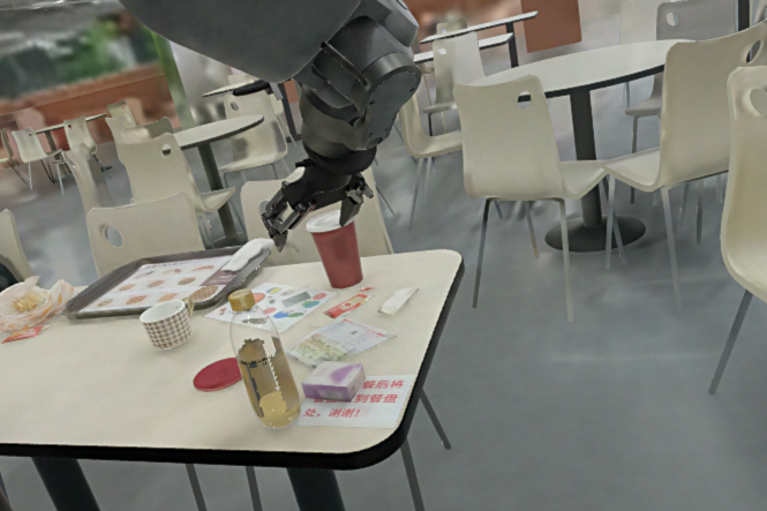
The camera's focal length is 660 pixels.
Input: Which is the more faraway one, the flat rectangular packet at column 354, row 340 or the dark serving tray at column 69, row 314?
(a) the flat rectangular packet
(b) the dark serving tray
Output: b
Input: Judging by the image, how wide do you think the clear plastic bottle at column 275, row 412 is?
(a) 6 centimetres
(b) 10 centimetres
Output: a
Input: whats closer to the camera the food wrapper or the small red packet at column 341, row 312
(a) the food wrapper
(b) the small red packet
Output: b
